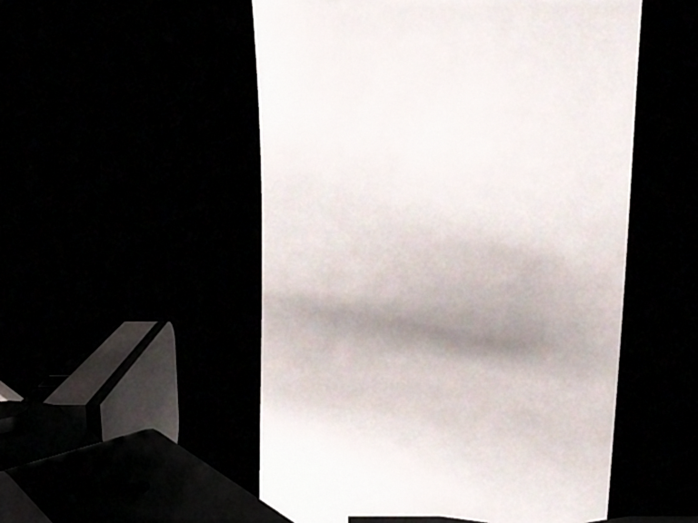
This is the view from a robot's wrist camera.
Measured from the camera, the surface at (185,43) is 5.5 inches away.
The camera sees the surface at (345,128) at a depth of 5.5 inches.
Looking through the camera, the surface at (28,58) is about 5.5 inches away.
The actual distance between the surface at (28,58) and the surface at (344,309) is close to 2.8 inches.
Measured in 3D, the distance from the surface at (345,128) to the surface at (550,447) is 2.8 inches.
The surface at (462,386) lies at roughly 5.8 inches from the camera.
